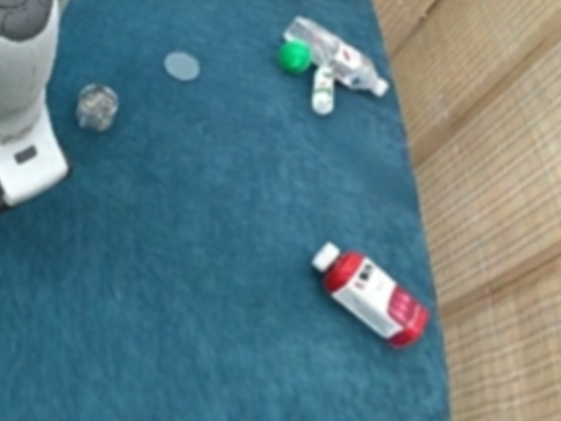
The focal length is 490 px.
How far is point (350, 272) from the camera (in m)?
0.67
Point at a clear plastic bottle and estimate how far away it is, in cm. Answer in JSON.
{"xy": [342, 56], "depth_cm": 94.3}
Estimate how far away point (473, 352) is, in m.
1.07
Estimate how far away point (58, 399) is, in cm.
45.4
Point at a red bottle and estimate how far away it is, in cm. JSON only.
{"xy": [352, 280], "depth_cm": 66.1}
